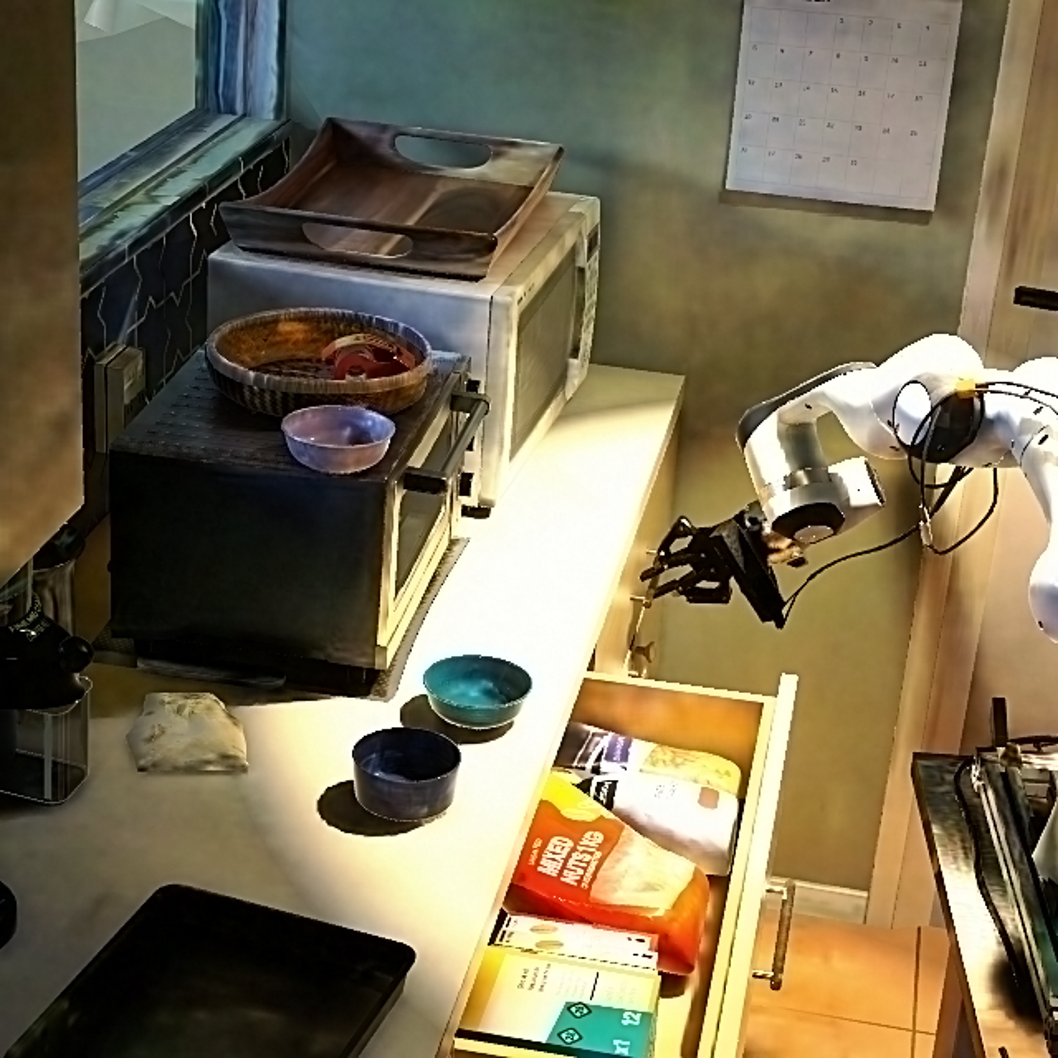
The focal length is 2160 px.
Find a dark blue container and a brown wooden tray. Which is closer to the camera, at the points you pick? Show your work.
Dark blue container: at (390, 786), depth ≈ 207.5 cm
Brown wooden tray: at (428, 235), depth ≈ 265.4 cm
Compare the depths: 207.5 < 265.4
Closer: dark blue container
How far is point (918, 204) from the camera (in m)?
3.113
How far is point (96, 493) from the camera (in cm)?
265.8
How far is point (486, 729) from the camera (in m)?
2.277
